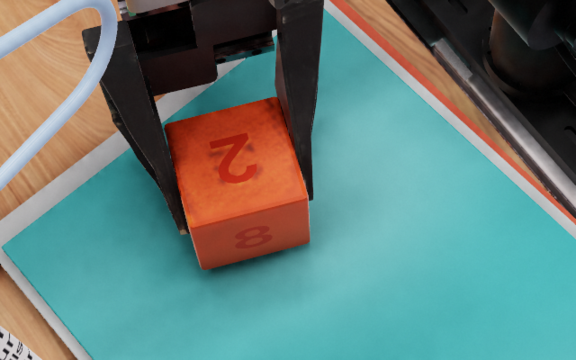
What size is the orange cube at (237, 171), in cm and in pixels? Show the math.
True size ≈ 8.2 cm
Edges: (222, 109), (259, 255)
Size in the image = sqrt((259 - 222)^2 + (255 - 109)^2) = 151 px
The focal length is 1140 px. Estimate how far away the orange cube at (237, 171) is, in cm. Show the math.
Distance from the camera = focal length * true size / size in the image = 1140 * 8.2 / 151 = 61.9 cm
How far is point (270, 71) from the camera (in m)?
0.672
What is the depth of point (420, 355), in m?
0.593
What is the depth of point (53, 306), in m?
0.618
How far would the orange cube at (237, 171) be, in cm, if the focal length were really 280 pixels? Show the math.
Distance from the camera = focal length * true size / size in the image = 280 * 8.2 / 151 = 15.2 cm
